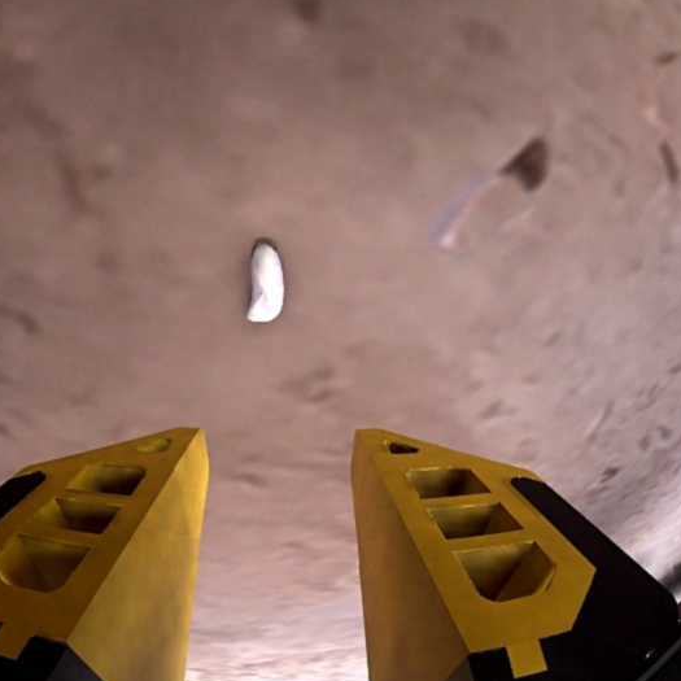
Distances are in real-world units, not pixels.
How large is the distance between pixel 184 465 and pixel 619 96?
0.159 m

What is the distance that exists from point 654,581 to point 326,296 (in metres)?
0.120

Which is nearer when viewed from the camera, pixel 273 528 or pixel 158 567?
pixel 158 567

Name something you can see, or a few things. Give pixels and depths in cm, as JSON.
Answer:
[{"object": "small white scrap", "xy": [267, 271], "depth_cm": 13.4}]

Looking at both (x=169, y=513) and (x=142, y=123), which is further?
(x=142, y=123)

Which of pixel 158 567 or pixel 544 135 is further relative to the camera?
pixel 544 135

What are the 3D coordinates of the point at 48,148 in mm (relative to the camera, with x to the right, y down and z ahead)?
(-84, -55, 110)

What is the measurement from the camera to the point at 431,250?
0.466ft

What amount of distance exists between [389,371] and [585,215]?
0.087 meters

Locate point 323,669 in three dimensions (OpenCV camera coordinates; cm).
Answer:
(-0.6, 28.4, 33.9)

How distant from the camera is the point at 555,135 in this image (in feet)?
0.411

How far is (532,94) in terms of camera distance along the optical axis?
0.387 ft

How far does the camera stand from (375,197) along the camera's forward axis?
13.1 centimetres

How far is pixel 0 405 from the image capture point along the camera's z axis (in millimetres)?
159

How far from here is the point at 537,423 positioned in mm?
190

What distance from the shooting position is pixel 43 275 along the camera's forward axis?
132 millimetres

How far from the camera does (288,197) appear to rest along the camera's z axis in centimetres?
12.8

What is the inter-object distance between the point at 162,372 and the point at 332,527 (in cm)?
11.3
